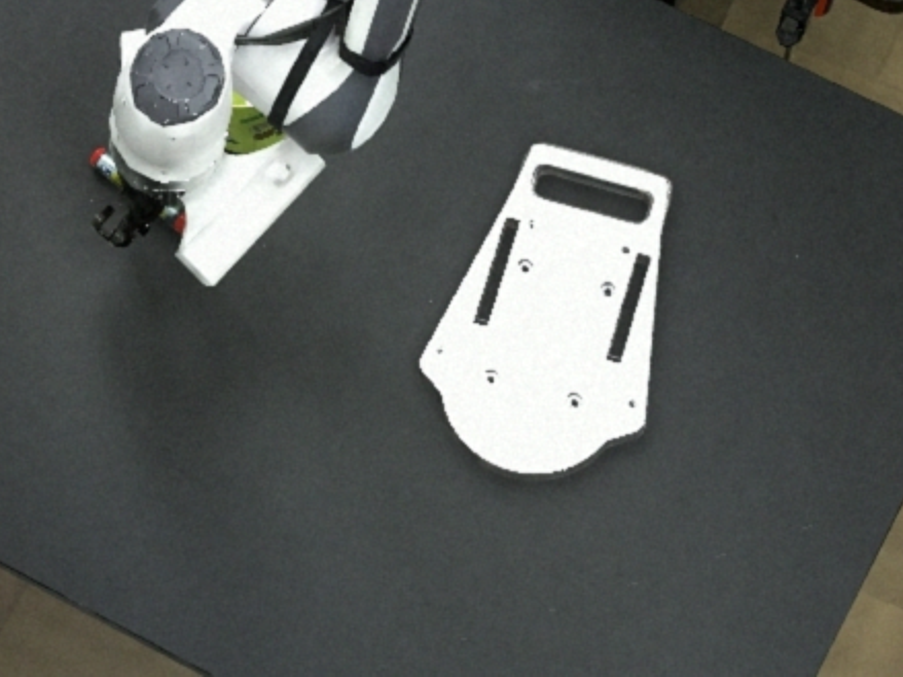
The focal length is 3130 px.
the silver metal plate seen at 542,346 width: 0.5 feet
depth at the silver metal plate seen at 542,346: 8.3 feet
